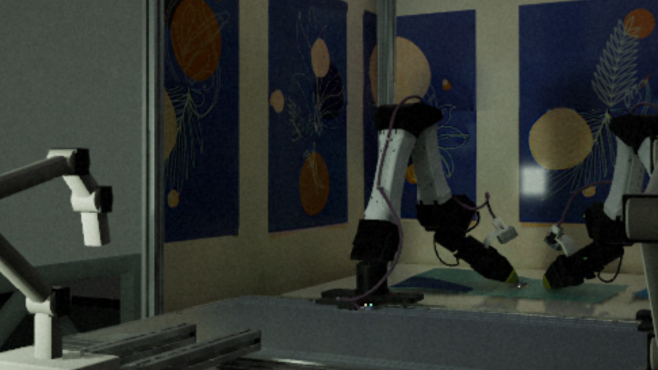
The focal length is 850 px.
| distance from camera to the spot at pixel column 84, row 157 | 1.01 m |
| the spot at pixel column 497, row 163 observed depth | 2.40 m |
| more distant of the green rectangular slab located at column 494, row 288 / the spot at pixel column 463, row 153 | the spot at pixel column 463, row 153 |
